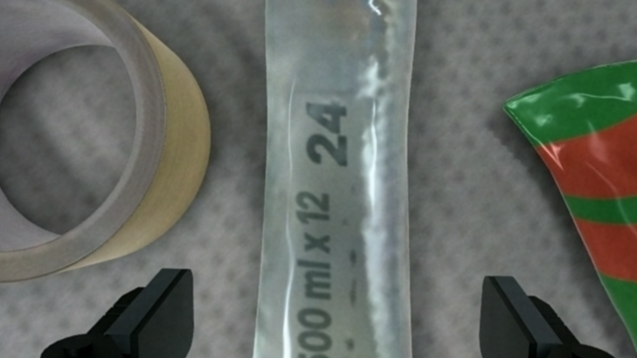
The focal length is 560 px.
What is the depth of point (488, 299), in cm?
14.0
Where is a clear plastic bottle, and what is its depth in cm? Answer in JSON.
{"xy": [357, 321], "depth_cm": 15.8}
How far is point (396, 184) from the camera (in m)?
0.17
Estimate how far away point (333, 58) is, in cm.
16.5
